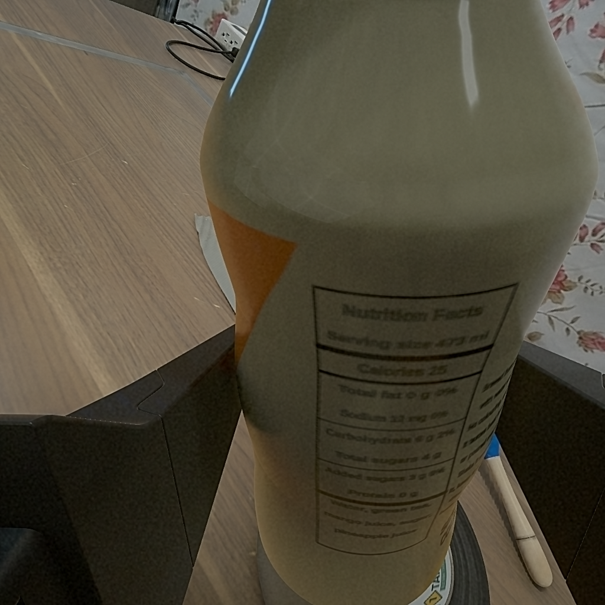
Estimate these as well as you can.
Tell me the distance from the viewpoint to the bottle at (425, 221).
Options: 4.2cm | 2.3cm | 1.3cm | 7.6cm
4.2cm
How much depth separates the spot at pixel (34, 406) from the spot at pixel (592, 292)?
Options: 39.3cm | 20.7cm
39.3cm
If you stretched a string from the spot at pixel (350, 438) straight to the bottle at (425, 221), how long would it be?
Options: 4.1cm | 8.0cm
4.1cm
I'd like the distance from the camera to the spot at pixel (501, 594).
Options: 14.9cm | 29.5cm | 58.6cm
29.5cm
